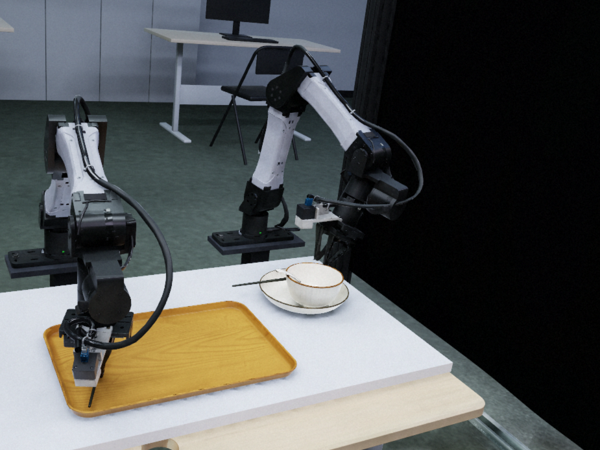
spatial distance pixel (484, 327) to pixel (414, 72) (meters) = 0.9
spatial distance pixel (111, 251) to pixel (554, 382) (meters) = 1.5
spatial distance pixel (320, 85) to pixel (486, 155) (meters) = 1.0
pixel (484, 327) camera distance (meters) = 2.2
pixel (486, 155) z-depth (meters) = 2.2
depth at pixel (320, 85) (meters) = 1.4
